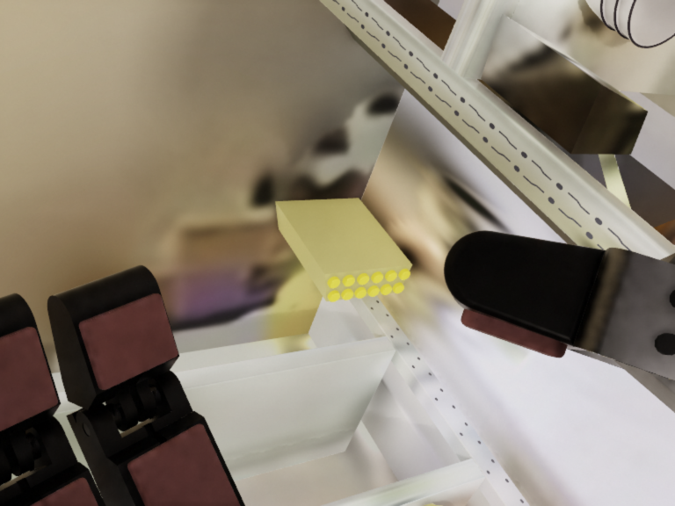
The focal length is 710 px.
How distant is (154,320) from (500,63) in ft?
2.35

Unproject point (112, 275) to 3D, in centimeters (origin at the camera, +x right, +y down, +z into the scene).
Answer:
(-6.1, 0.6, 19.3)

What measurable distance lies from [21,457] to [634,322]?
0.15 metres

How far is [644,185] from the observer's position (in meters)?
1.01

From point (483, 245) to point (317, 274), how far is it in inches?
62.33

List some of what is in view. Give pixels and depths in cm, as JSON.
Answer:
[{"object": "dark brown box", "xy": [600, 117], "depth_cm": 73.9}]

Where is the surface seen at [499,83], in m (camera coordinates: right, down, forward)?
(0.190, -0.199, 0.832)

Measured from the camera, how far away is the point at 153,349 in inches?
7.53

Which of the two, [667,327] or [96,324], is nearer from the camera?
[667,327]

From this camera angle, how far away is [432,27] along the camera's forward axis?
1330mm

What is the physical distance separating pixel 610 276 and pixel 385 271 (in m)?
1.64

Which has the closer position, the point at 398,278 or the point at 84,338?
the point at 84,338

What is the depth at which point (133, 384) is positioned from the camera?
0.20 meters

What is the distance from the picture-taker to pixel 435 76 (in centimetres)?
88.0

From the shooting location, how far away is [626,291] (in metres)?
0.12

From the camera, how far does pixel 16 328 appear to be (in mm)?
170

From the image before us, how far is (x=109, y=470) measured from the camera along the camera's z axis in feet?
0.62

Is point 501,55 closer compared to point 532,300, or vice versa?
point 532,300
